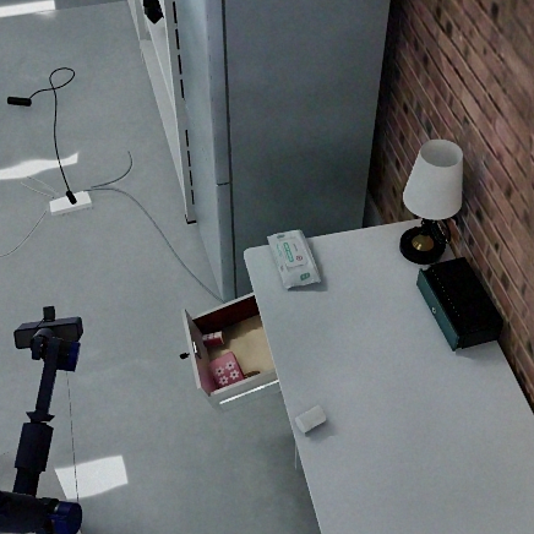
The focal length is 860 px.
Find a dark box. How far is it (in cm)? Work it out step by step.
Position in the image: (445, 284)
Edge pixels: (438, 263), (482, 344)
Span in pixels = √((482 − 438)² + (344 − 263)²) = 92 px
Real span ≈ 25.4 cm
Depth = focal length × real span ÷ span in pixels = 860 × 25.4 ÷ 92 = 237.4 cm
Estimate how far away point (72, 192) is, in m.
3.751
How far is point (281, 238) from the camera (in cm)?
251.9
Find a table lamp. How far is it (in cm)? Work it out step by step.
Position in the image: (432, 188)
Edge pixels: (403, 199), (461, 204)
Span in pixels = √((461 − 403)² + (204 − 199)²) = 58 px
Real span ≈ 15.8 cm
Depth = focal length × real span ÷ span in pixels = 860 × 15.8 ÷ 58 = 234.3 cm
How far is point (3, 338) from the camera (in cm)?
323.9
